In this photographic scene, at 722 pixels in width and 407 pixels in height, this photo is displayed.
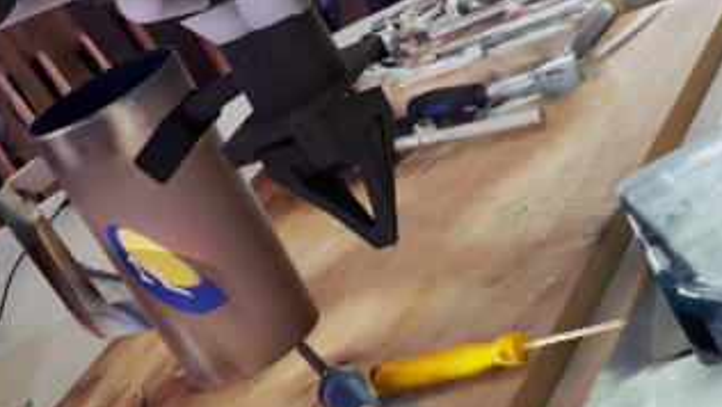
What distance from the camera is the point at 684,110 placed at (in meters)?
1.368

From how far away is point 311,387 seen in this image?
1.228 metres

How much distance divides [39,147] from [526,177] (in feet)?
1.101

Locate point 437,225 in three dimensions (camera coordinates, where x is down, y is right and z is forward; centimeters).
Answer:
(1.5, 5.2, 137.2)

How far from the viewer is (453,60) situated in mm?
1700

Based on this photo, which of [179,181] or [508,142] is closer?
[179,181]

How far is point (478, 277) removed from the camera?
1252 mm

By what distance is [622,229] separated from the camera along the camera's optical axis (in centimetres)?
124.1

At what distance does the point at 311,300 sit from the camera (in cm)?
132.7

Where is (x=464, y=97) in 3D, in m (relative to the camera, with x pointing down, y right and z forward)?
(-0.082, 0.080, 1.536)

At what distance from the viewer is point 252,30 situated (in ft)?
3.446

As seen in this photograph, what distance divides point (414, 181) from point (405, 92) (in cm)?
14.9

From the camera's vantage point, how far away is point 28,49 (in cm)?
224.3

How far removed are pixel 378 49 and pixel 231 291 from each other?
0.820 ft

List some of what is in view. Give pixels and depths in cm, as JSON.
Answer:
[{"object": "yellow screwdriver", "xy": [487, 353], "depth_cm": 111.4}, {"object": "metallic mug", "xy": [241, 296], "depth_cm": 127.9}, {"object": "pale teal case", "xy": [704, 218], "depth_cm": 110.4}]

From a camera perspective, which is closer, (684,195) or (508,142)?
(684,195)

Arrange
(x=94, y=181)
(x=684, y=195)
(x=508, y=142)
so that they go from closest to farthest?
(x=684, y=195), (x=94, y=181), (x=508, y=142)

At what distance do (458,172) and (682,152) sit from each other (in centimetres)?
27.1
